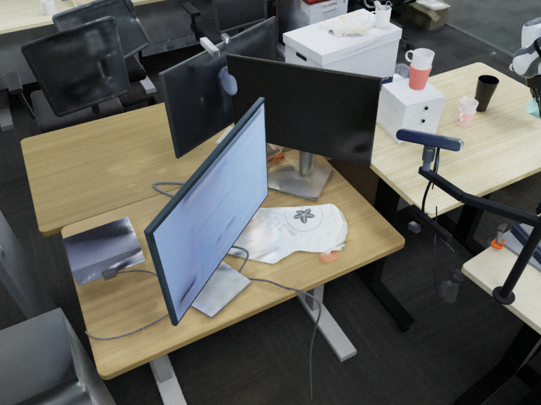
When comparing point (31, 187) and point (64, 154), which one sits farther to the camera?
point (64, 154)

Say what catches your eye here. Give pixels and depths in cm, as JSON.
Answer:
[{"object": "white cup", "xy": [420, 57], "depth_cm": 159.2}, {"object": "black cup", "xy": [483, 85], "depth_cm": 178.1}, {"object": "monitor", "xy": [231, 191], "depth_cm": 125.8}, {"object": "coral-red cup", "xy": [414, 81], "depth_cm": 165.8}, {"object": "mug", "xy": [378, 22], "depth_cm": 218.8}]

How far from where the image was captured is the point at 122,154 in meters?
1.996

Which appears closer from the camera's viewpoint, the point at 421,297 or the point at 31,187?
the point at 31,187

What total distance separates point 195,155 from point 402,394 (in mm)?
1331

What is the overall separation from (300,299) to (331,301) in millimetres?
159

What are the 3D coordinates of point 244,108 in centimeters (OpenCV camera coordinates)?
(-9.4, -33.7, 166.5)

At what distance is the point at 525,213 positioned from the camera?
1.140m

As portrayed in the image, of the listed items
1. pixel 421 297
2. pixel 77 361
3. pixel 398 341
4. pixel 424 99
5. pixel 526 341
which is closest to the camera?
pixel 77 361

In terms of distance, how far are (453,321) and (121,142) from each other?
174.4cm

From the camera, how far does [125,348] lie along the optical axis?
1.320 meters

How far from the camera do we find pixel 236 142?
119.7 centimetres

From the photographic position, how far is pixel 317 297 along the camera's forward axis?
2.140 meters

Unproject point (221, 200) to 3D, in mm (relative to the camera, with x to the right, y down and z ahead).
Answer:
(-128, -7, 1220)

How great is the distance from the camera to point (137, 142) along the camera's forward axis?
205.9 cm

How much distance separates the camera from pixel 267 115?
1.641 meters

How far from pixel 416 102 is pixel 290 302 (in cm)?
114.8

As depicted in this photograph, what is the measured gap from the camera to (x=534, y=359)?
203.7 cm
